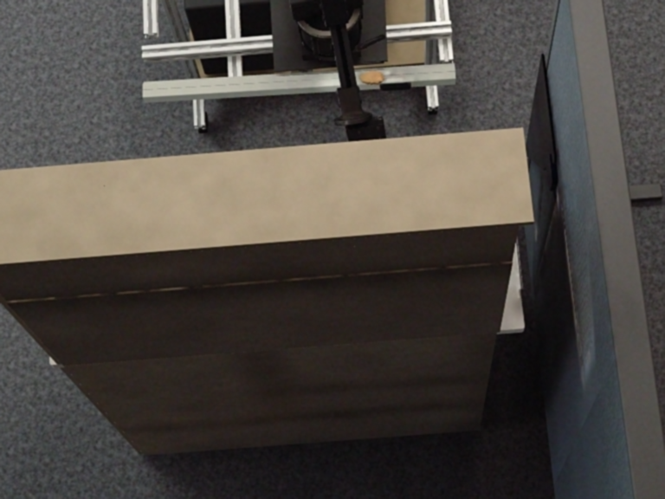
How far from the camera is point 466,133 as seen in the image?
166.4 cm

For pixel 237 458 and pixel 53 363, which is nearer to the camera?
pixel 53 363

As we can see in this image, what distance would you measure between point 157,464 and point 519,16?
1108mm

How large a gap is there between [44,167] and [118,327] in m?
0.29

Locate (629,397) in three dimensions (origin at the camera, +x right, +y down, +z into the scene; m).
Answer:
(0.348, 0.173, 1.738)

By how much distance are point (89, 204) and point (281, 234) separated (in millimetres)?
220

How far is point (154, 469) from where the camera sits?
8.687ft

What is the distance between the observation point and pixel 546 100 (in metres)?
2.20

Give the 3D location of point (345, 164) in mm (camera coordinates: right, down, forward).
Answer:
(14, -96, 1660)

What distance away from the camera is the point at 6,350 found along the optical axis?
8.975 ft

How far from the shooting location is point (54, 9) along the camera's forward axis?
2.96 metres

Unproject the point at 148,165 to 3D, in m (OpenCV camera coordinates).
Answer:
(-0.208, -0.094, 1.673)

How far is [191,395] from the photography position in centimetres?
225.9

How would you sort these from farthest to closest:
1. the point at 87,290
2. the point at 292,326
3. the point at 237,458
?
the point at 237,458, the point at 292,326, the point at 87,290

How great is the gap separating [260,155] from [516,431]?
1131 millimetres

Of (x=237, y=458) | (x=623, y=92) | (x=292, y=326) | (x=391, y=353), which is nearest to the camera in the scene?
(x=292, y=326)

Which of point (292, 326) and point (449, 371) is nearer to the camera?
point (292, 326)

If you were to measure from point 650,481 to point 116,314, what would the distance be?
67.5cm

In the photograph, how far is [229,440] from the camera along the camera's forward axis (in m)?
2.58

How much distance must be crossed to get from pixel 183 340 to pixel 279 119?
0.96 metres

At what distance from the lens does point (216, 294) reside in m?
1.79

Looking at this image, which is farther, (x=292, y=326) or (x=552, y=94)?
(x=552, y=94)

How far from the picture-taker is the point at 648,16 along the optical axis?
9.457 feet
